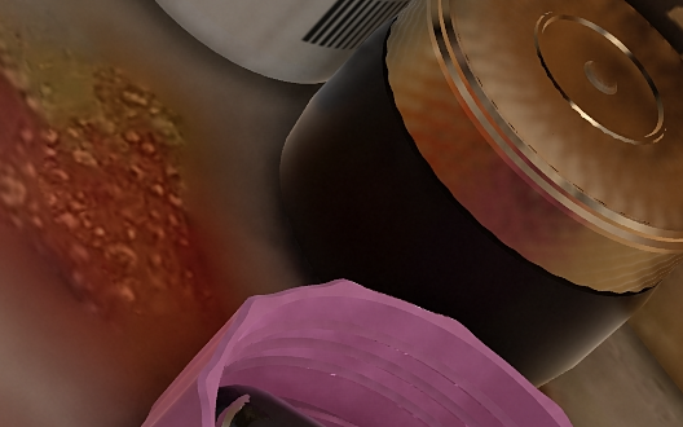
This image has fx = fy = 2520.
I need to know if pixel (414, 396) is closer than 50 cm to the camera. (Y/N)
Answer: Y.
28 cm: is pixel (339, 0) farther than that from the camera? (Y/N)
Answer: Y.
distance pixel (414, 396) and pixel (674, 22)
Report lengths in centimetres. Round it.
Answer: Around 8 cm.
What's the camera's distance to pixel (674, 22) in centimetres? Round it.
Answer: Around 38 cm.
